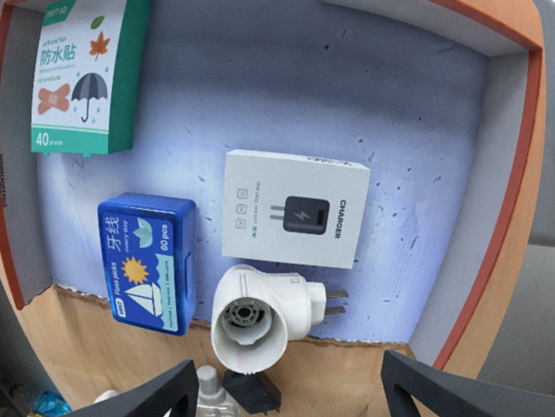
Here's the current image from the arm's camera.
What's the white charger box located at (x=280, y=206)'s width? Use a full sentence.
For the white charger box located at (x=280, y=206), the width is 7.2 cm.

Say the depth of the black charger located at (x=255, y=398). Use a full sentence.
In this image, the depth of the black charger located at (x=255, y=398) is roughly 20.8 cm.

